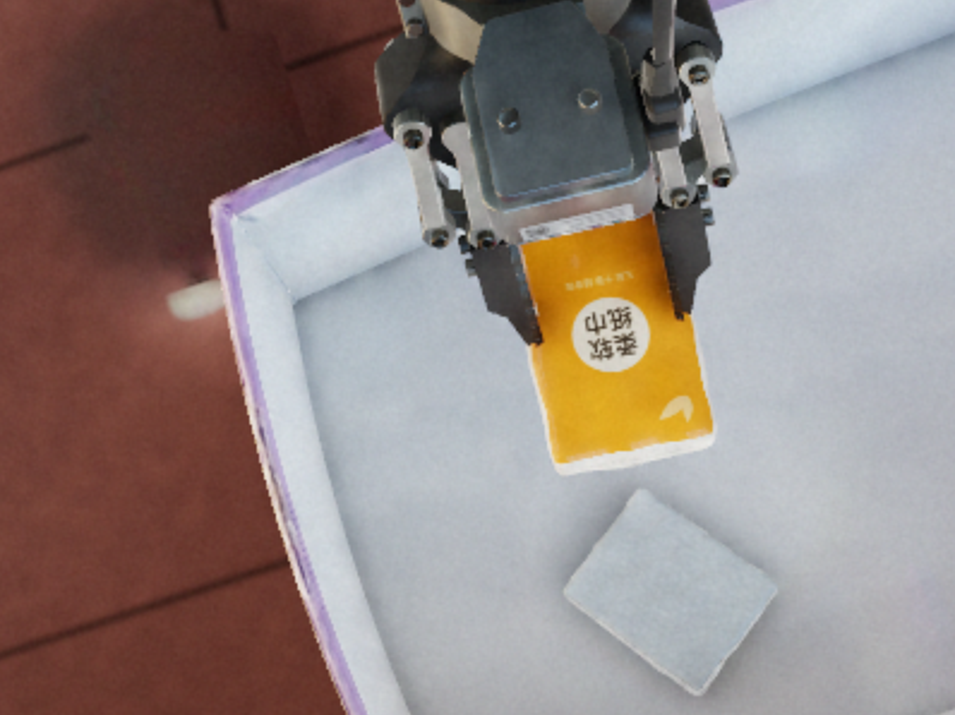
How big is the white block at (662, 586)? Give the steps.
Actual span: about 5.9 cm
Opposite edges: (599, 540), (740, 642)
Apparent span = sqrt((740 - 599)^2 + (642 - 540)^2) = 174 px
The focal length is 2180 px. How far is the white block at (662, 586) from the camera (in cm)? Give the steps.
Distance = focal length * actual span / apparent span = 2180 * 5.9 / 174 = 73.9 cm
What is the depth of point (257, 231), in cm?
75.3
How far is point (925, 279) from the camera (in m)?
0.790
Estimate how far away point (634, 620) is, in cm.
75.0
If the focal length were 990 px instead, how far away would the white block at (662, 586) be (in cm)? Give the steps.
Distance = focal length * actual span / apparent span = 990 * 5.9 / 174 = 33.6 cm
